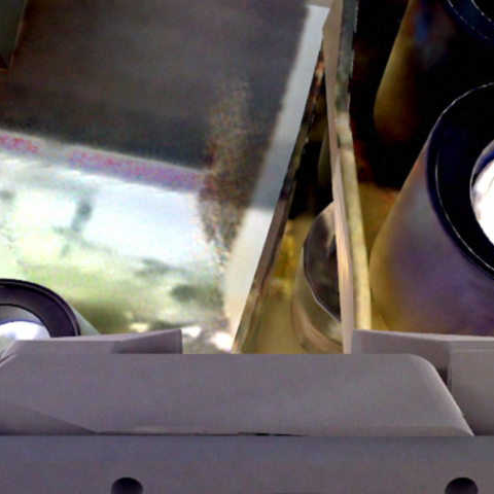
From the hand camera's perspective, pixel x=289, y=43 is offset from the gripper centerline by nine centimetres up.
Right now, pixel x=240, y=205 is thirty-three centimetres from the gripper tips.
Measured against the claw, pixel x=289, y=43 lies right.
The sideways correction needed to align the end effector with pixel x=19, y=254 is seventeen centimetres to the left.
